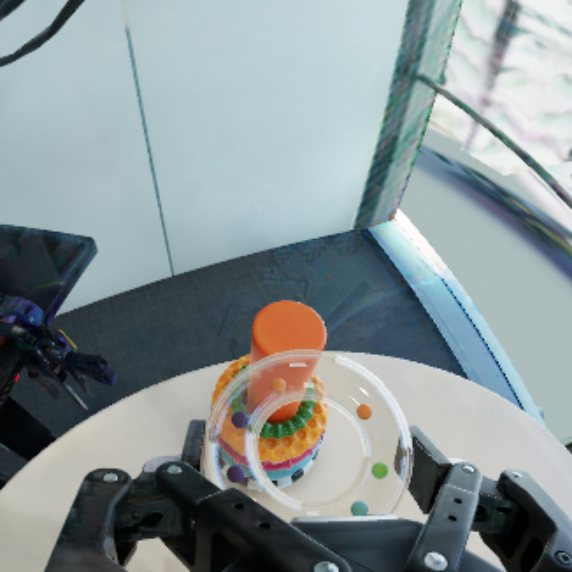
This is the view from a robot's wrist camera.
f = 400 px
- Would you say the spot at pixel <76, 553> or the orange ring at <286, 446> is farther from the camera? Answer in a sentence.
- Of the pair the spot at pixel <76, 553> and the orange ring at <286, 446>, the one farther out is the orange ring at <286, 446>.
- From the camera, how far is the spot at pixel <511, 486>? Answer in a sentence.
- Seen from the camera, the spot at pixel <511, 486> lies at a depth of 10.6 cm.
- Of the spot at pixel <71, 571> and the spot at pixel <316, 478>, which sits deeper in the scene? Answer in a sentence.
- In this photo, of the spot at pixel <71, 571> and the spot at pixel <316, 478>, the more distant one is the spot at pixel <316, 478>.
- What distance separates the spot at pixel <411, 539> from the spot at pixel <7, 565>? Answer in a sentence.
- The vector from the spot at pixel <411, 539> to the spot at pixel <7, 565> has a length of 38.2 cm.
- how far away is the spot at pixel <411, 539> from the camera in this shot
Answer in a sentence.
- The spot at pixel <411, 539> appears at a camera distance of 8.1 cm.
